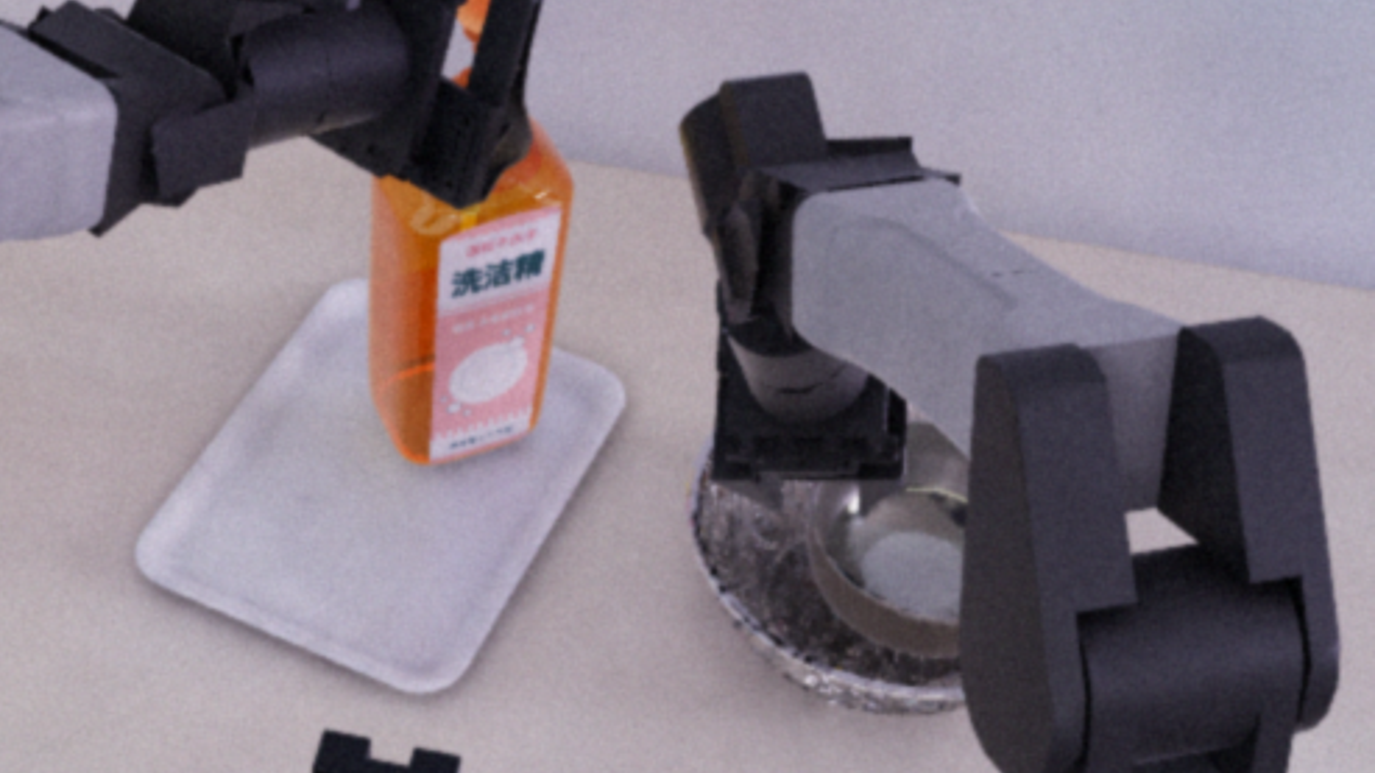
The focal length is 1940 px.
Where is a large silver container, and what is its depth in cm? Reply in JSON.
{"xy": [765, 643], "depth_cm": 93.6}
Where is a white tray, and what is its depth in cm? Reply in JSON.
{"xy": [436, 579], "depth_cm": 104.5}
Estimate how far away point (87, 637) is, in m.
1.016
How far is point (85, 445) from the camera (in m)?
1.091
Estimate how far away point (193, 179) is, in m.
0.725
